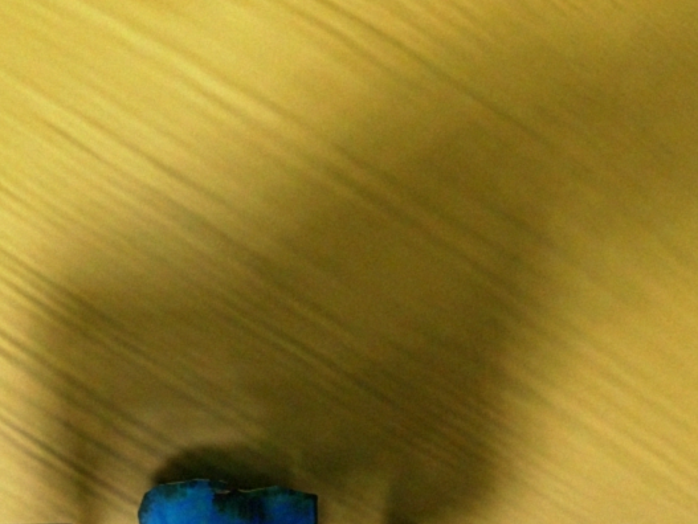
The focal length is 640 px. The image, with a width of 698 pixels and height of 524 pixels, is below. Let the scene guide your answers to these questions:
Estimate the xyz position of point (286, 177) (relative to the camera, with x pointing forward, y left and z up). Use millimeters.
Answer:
(141, 14, 19)

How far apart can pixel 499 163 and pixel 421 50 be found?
32 mm

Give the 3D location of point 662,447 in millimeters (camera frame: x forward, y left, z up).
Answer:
(161, -89, -51)

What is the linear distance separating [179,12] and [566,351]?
12.3 cm

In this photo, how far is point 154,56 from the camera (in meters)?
0.135

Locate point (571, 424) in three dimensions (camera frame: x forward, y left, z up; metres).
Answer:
(0.156, -0.058, -0.041)

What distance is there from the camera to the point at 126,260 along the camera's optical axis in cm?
13.8

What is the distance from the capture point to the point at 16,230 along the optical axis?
134mm

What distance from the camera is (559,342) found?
0.503 feet

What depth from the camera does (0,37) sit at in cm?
13.0

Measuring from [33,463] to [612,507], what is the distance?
154 mm

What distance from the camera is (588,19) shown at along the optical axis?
14.9cm

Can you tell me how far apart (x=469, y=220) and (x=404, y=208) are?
0.052 feet

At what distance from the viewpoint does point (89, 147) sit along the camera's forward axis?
0.135m

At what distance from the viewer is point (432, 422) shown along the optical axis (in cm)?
15.0

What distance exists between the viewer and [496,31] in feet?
0.478
